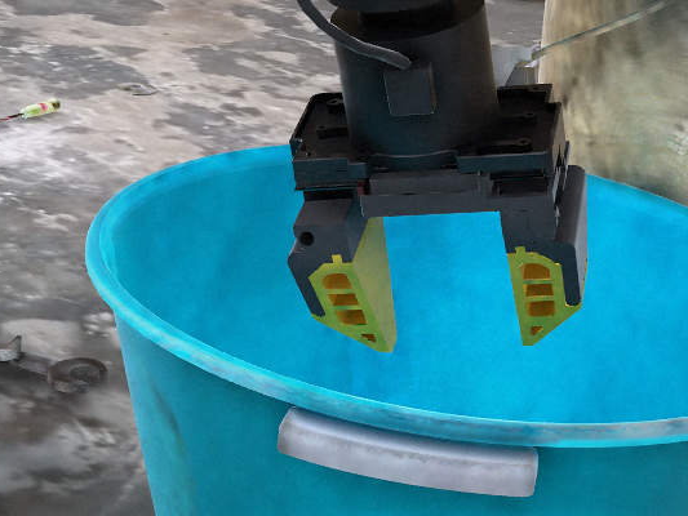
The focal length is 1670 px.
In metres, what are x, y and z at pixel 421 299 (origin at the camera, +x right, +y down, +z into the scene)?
(0.036, 0.020, 0.782)

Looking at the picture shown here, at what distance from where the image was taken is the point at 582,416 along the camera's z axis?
29.86 inches

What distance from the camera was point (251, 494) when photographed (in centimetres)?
56.6

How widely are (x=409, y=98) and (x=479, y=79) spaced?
32 millimetres

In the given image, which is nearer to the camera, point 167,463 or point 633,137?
point 167,463

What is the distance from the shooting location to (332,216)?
0.633 meters

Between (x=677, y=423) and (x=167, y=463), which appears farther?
(x=167, y=463)

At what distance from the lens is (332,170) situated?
2.028ft

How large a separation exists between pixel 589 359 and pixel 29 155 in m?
0.504

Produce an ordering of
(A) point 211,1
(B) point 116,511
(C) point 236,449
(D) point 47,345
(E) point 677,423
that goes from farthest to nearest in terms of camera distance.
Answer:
(A) point 211,1 > (D) point 47,345 > (B) point 116,511 > (C) point 236,449 > (E) point 677,423

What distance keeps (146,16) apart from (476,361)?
80.8 centimetres

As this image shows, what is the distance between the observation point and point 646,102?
2.460 ft

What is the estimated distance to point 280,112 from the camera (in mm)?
1288

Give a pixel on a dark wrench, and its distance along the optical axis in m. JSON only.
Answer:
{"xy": [85, 365], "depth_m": 0.820}

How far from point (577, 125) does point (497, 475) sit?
32.0 centimetres

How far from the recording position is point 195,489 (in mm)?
590

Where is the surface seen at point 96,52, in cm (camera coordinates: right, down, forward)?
(-20.3, -16.9, 137.3)

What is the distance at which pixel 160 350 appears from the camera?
0.568 m
